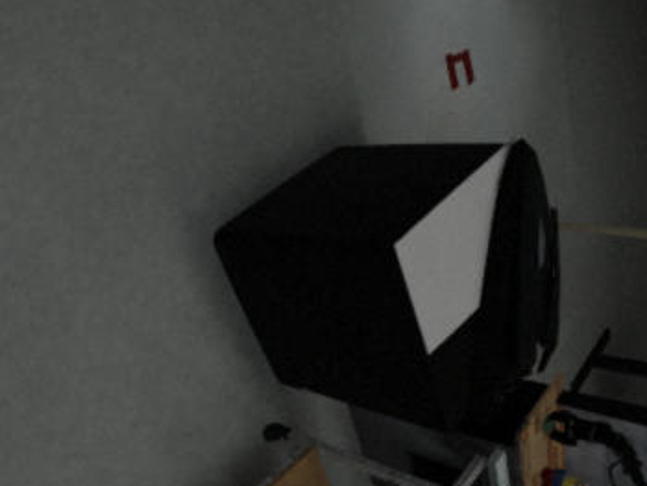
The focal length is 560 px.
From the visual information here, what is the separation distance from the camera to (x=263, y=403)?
1.293m

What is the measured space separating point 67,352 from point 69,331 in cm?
3.7

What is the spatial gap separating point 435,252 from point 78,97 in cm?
68.8

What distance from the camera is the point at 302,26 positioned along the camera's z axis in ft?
4.261

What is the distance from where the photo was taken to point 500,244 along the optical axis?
3.313 ft

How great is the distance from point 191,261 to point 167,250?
0.062 m

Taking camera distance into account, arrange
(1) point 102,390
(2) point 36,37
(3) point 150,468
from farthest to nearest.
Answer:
(3) point 150,468 → (1) point 102,390 → (2) point 36,37

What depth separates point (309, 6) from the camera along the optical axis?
1308mm

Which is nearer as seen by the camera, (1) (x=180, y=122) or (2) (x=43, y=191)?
(2) (x=43, y=191)

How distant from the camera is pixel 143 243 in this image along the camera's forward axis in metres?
1.060

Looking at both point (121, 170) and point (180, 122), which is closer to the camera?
point (121, 170)

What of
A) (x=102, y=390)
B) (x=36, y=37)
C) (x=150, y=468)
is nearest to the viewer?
(x=36, y=37)

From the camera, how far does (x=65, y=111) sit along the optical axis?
926 millimetres

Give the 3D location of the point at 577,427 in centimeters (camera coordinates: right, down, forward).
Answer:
(57.1, 41.5, 113.1)

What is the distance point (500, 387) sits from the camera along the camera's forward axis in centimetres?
101.3

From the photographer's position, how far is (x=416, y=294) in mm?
865

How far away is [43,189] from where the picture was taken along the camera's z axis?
35.80 inches

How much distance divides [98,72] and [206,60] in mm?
242

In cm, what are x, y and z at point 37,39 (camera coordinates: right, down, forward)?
(-50.8, -36.3, 87.1)

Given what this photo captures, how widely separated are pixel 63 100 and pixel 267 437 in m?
0.848

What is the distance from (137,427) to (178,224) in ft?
1.350

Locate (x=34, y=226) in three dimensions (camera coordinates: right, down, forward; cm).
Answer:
(-50.5, -4.2, 90.1)
